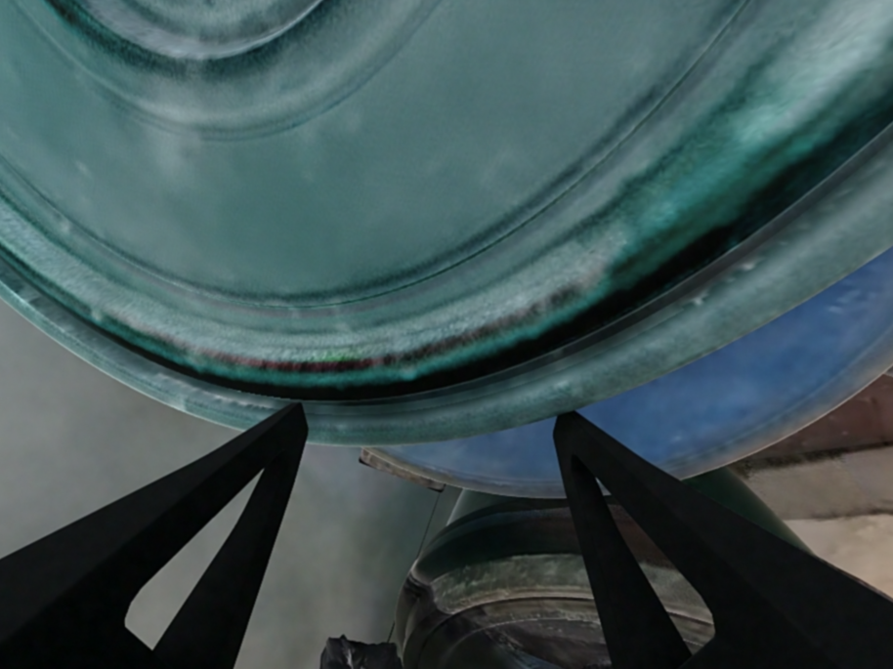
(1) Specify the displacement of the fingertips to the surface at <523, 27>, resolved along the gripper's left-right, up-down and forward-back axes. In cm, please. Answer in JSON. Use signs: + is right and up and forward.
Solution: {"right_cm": 2.3, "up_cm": 10.7, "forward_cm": 2.5}
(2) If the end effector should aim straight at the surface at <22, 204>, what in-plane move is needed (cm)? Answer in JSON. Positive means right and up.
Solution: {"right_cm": -18.5, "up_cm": 5.9}
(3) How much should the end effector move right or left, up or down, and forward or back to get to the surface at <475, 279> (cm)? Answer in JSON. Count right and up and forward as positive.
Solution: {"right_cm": 1.4, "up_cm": 4.4, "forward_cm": 1.6}
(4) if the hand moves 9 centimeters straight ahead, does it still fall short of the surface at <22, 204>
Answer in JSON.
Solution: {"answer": false}
